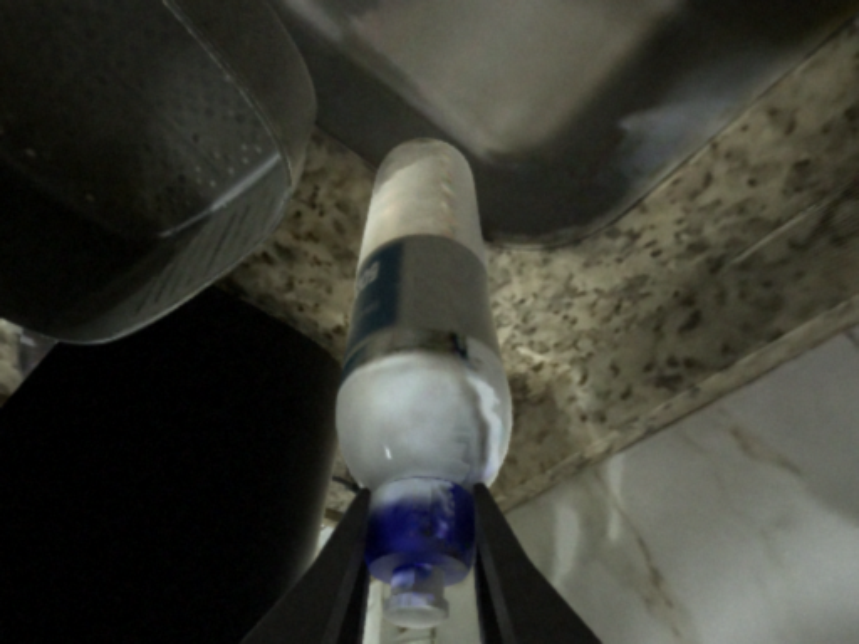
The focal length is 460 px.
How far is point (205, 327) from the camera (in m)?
0.32
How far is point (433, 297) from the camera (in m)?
0.15
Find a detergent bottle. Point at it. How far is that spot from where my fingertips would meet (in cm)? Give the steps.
Where the fingertips would meet: pixel (421, 500), depth ≈ 13.1 cm
Detergent bottle: pixel (413, 250), depth ≈ 16.8 cm
Ahead = object depth − fingertip depth = 16.8 − 13.1 = 3.7 cm
Right of the fingertips ≈ -0.4 cm
Down from the fingertips ≈ -7.6 cm
Distance = √(ahead² + right² + down²) = √(3.7² + (-0.4)² + (-7.6)²) = 8.5 cm
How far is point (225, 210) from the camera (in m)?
0.30
